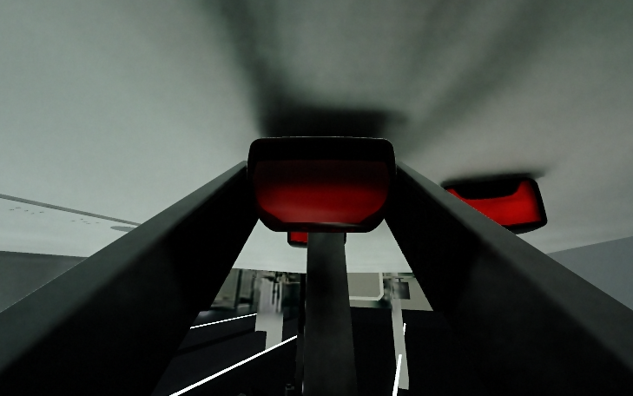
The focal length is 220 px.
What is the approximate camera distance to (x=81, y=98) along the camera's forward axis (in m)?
0.082

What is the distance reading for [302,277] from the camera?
0.721ft

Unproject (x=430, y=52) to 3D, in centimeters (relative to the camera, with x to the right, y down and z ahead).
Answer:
(3.2, -4.1, 6.1)

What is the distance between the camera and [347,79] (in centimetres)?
7.0

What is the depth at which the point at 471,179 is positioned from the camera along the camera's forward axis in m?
0.136

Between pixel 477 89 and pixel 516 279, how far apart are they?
0.224 feet

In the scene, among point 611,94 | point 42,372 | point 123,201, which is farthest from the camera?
point 123,201

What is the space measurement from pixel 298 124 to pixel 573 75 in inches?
3.59

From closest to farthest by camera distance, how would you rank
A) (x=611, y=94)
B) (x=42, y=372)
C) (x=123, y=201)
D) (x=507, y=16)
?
(x=42, y=372)
(x=507, y=16)
(x=611, y=94)
(x=123, y=201)

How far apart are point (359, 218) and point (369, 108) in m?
0.041

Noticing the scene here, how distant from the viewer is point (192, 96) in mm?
79

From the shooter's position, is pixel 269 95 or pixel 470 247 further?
pixel 269 95

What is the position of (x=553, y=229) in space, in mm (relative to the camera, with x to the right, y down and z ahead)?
(289, 39, 259)

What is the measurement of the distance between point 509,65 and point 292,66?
0.213 ft

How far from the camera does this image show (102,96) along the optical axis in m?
0.080

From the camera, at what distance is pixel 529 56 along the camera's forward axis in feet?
0.200

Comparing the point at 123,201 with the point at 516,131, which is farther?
the point at 123,201

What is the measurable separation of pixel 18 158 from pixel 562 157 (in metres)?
0.289

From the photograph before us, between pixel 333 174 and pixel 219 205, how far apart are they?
0.034m

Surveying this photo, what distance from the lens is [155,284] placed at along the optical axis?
38 mm

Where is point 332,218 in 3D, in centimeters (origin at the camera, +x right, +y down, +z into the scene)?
(0.6, 0.7, 7.5)

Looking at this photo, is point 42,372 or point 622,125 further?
point 622,125

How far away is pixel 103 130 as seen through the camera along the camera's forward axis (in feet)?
0.325
